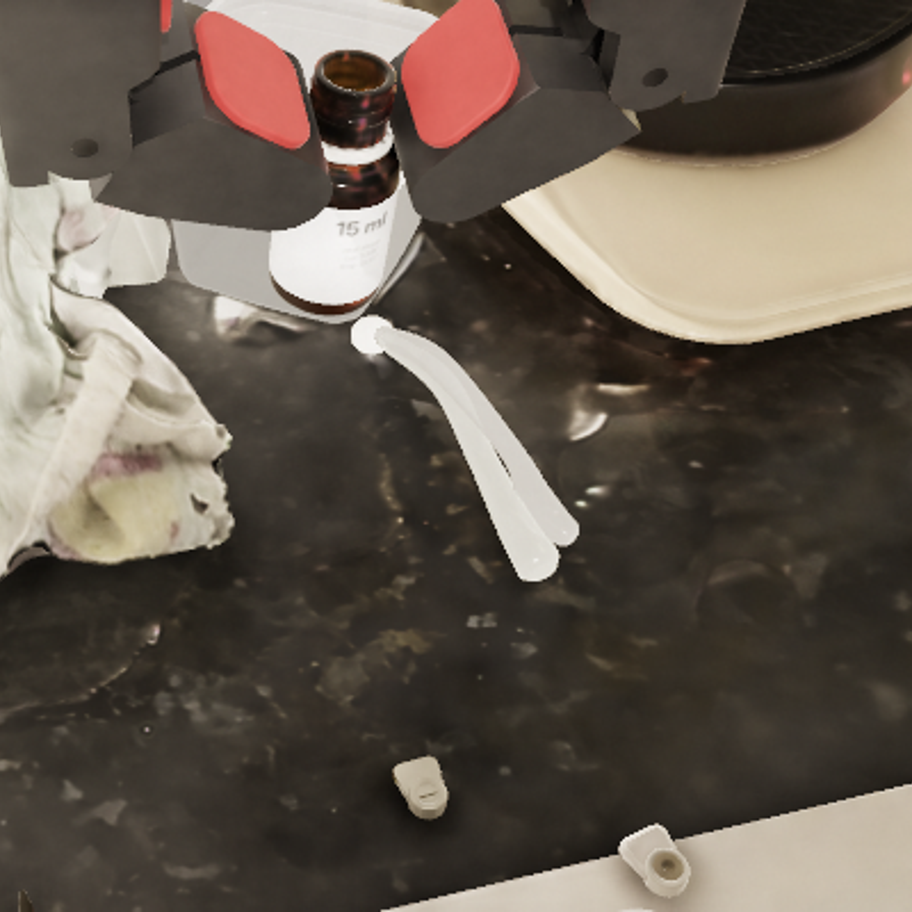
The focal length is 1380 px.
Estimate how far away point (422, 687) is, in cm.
35.2
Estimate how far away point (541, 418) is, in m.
0.418
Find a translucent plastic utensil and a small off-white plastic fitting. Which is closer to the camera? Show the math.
Translucent plastic utensil: at (511, 509), depth ≈ 37.5 cm
Small off-white plastic fitting: at (427, 799), depth ≈ 32.6 cm
Depths: 32.6 < 37.5
Closer: small off-white plastic fitting
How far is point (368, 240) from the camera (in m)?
0.362
